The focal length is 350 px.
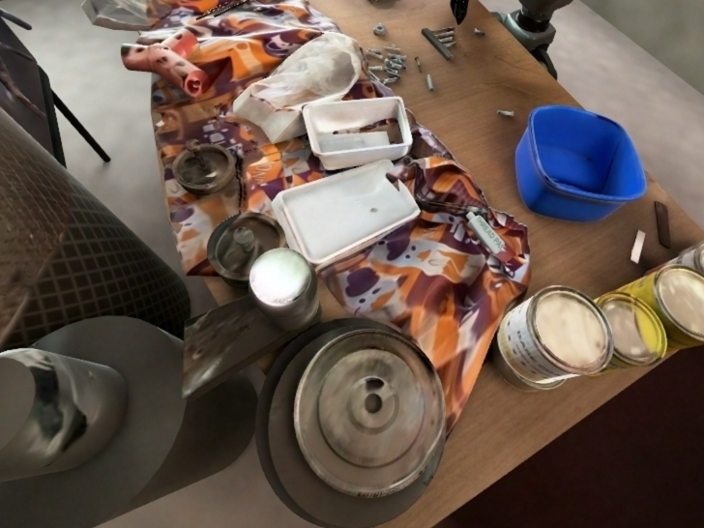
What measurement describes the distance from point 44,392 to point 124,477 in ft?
0.65

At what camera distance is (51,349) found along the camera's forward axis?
0.62m

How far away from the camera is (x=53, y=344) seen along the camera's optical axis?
628 millimetres

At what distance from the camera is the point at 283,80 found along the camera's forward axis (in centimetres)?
67.2

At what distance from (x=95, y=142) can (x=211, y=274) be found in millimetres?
1272

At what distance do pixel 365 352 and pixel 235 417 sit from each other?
0.60m

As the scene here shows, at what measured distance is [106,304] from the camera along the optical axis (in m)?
0.83

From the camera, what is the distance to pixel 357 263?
1.854ft

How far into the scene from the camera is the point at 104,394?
0.54 m

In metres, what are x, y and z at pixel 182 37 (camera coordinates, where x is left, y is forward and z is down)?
(0.341, 0.691, -0.465)

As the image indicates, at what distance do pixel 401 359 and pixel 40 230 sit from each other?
0.64 m

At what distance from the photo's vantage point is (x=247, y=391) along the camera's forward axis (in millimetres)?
1058

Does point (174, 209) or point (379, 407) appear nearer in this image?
point (379, 407)

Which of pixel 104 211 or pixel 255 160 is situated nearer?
pixel 255 160

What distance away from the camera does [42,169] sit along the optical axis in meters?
0.64

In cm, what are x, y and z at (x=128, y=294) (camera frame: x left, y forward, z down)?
(52.8, 89.7, 6.4)

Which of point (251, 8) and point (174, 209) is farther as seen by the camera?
point (251, 8)
